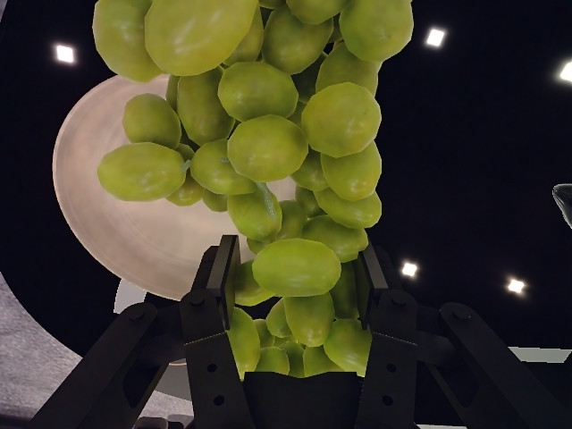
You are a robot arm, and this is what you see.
(1) Checking: how far is the point at column 298, row 195 from my camera right now? Answer in a sentence.
Solution: The distance from the camera to the point at column 298, row 195 comes out to 15.0 cm.
(2) How far off is the point at column 318, row 210 from whoever took this picture? Answer in a sentence.
Solution: The point at column 318, row 210 has a depth from the camera of 14.6 cm.
(3) Does the point at column 352, row 319 sit beyond the 30 cm mark from the camera? True or false?
Solution: false
(4) I'm checking: the point at column 334, row 96 further than 6 cm from the camera? True or false?
Solution: true
(5) Which one's further back, the point at column 127, row 13 or the point at column 369, row 261? Answer in a sentence.
Solution: Comparing the point at column 127, row 13 with the point at column 369, row 261, the object at greater depth is the point at column 369, row 261.
